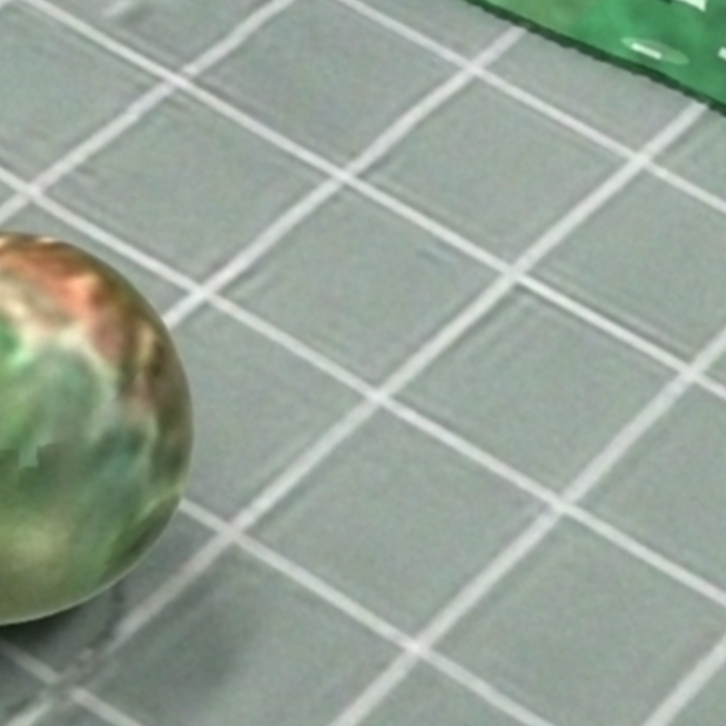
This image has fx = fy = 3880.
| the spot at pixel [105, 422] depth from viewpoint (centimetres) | 60 |
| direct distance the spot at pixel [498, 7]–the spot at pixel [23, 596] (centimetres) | 22 |
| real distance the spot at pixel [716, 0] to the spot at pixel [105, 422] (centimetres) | 24 |
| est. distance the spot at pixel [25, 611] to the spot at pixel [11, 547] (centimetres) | 2 |
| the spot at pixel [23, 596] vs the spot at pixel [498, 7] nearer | spot at pixel [23, 596] |
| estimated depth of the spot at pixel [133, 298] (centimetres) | 61 |
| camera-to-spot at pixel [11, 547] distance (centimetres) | 60 |
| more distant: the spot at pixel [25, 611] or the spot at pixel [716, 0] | spot at pixel [716, 0] |
